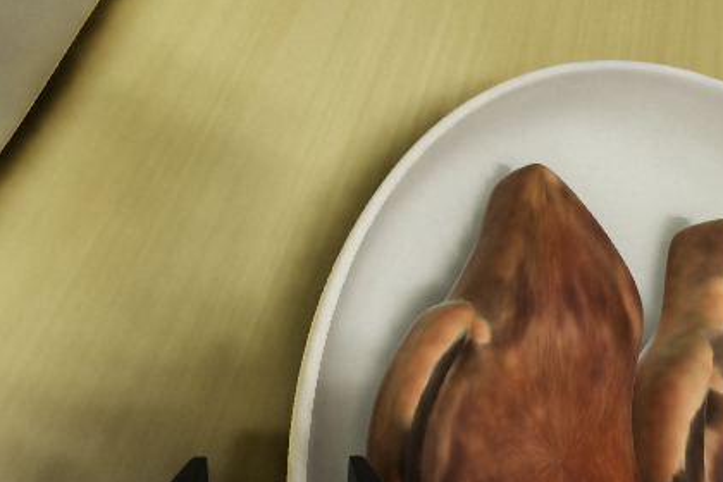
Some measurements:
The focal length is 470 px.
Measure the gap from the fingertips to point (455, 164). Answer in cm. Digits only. 9.3
